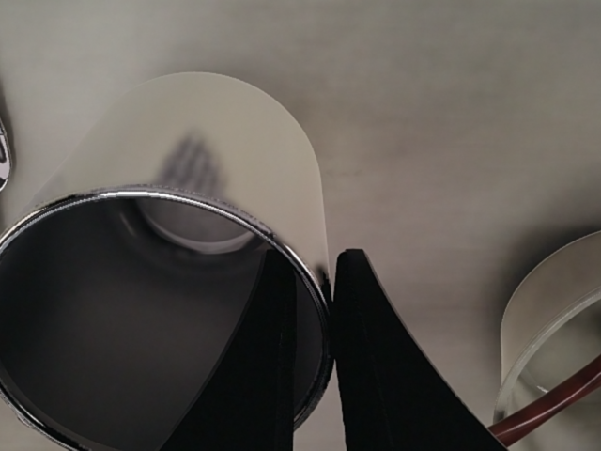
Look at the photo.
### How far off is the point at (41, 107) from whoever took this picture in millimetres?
Close to 208 millimeters.

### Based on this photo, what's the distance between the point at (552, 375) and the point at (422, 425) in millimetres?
Looks like 216 millimeters.

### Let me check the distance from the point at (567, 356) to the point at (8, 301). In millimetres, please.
It comes to 231 millimeters.

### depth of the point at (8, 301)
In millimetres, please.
I'd estimate 116 millimeters.

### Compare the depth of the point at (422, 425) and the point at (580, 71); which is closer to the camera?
Should be the point at (422, 425).

